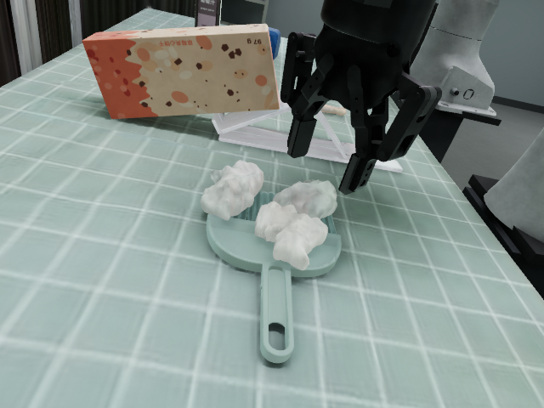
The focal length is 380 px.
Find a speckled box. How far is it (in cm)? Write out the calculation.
Position in the image: (126, 66)
Endpoints: (95, 76), (274, 66)
Size in the image = sqrt((274 - 95)^2 + (76 - 66)^2) = 179 px
Actual size: about 20.7 cm
Distance = focal length * actual size / size in the image = 380 * 20.7 / 179 = 43.9 cm
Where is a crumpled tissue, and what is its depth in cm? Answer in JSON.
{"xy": [240, 193], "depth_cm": 33.8}
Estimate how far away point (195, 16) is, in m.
0.93
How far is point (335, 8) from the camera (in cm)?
25.6
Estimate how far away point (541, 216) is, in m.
0.41
